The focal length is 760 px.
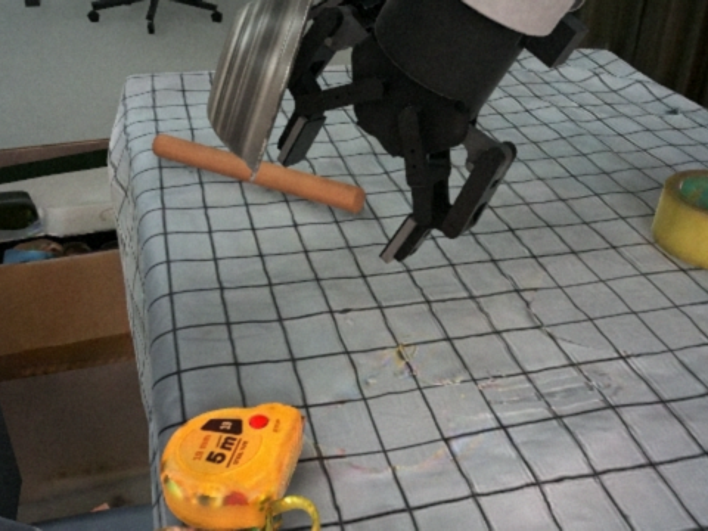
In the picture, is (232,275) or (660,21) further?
(660,21)

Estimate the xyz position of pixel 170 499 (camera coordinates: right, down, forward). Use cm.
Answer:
(-9.4, 12.0, 39.1)

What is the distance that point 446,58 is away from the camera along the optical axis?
37.7cm

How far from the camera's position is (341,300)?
58.4cm

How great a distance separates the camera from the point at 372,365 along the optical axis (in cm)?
52.2

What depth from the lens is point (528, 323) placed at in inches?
22.40

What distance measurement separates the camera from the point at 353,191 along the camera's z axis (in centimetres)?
69.6

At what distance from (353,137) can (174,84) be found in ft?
0.913

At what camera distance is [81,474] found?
123.9 centimetres

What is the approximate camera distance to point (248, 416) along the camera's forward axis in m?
0.423

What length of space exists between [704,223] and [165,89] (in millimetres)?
666

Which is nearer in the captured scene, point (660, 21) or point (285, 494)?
point (285, 494)

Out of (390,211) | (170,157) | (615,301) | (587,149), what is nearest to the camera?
(615,301)

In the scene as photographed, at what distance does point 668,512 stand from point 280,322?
285mm

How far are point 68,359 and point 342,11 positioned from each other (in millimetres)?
688

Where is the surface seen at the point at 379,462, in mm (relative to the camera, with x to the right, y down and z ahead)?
(15, 116, 447)

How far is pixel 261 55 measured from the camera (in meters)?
0.442

